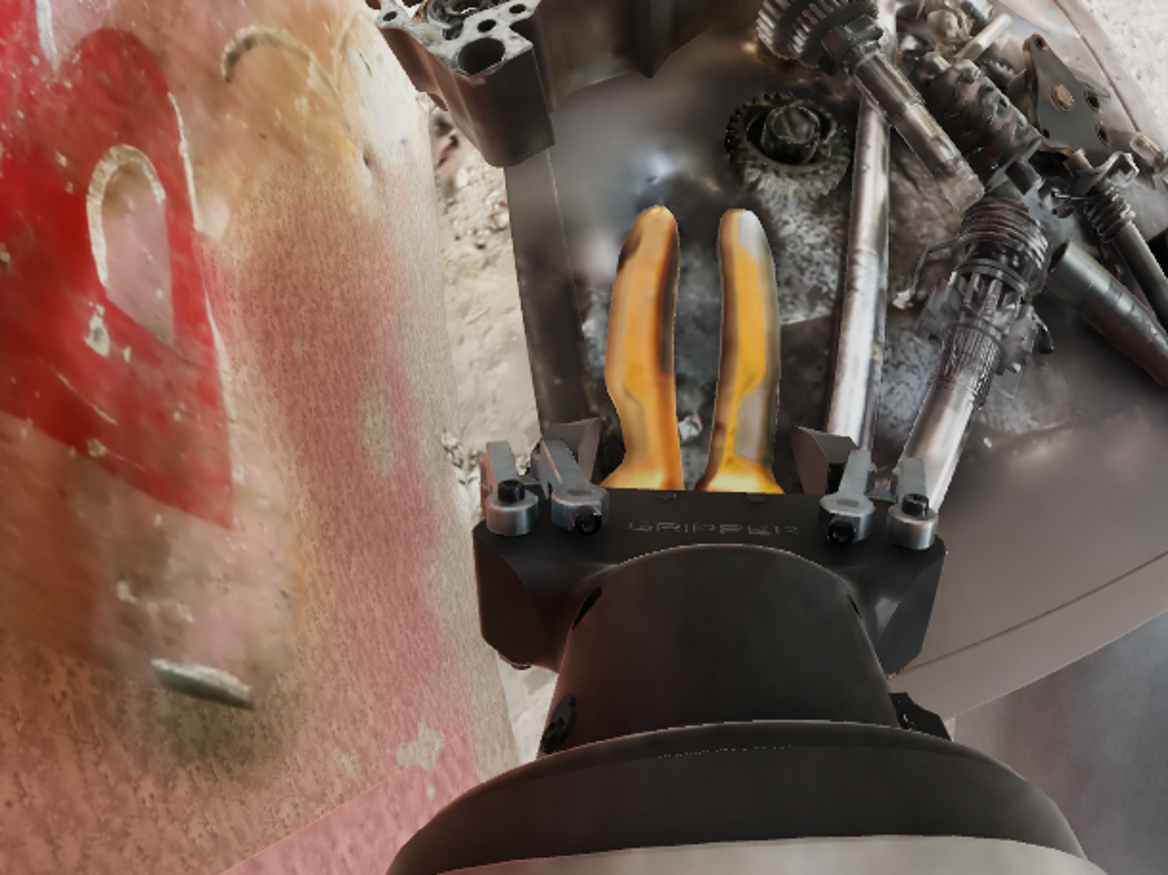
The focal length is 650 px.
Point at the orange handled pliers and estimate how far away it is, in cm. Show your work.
Location: (638, 295)
Edges: (606, 347), (673, 347)
Apparent size = 673 - 606 = 67 px
Real size: about 2.4 cm
Distance = focal length * real size / apparent size = 650 * 2.4 / 67 = 23.3 cm
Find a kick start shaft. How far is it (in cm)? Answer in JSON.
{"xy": [1000, 263], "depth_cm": 21.1}
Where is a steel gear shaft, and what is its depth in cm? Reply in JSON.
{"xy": [826, 35], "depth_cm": 24.1}
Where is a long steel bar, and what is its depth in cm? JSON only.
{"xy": [854, 351], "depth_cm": 22.4}
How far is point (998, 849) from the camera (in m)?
0.027
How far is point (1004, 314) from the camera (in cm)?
20.1
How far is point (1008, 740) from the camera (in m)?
0.430
